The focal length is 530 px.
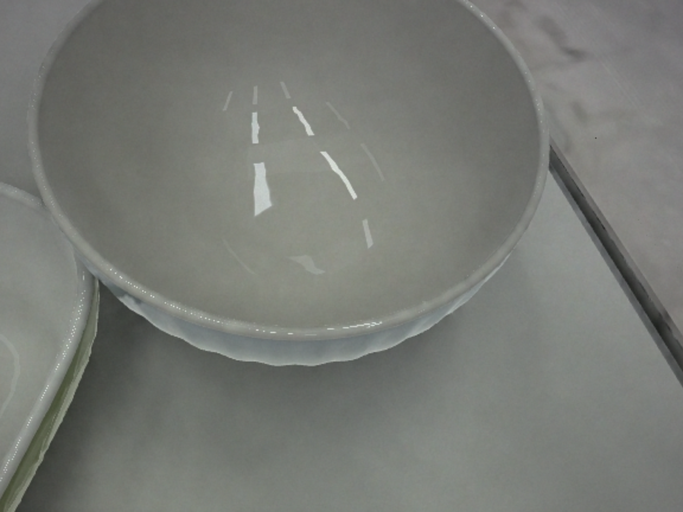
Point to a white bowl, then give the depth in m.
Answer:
[319, 180], 0.180 m

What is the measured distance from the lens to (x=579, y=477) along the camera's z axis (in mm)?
154

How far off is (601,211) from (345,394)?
112mm

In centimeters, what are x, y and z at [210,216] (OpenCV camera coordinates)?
(-4.1, -1.2, 16.6)

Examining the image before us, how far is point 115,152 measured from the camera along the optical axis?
14.8cm

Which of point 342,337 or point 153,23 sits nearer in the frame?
point 342,337

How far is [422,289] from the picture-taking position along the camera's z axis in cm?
14.3

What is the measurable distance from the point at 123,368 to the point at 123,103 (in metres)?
0.08

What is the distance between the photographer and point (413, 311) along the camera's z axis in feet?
0.33

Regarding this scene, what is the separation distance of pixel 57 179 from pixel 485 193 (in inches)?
4.22

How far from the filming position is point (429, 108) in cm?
16.8

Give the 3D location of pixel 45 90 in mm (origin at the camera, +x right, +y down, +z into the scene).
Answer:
(-66, -37, 117)

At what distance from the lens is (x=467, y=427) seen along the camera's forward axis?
15.7cm

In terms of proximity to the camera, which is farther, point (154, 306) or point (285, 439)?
point (285, 439)

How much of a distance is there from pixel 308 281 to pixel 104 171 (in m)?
0.07

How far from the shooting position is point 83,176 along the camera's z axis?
0.436ft

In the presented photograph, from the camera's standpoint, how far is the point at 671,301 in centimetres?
17.7
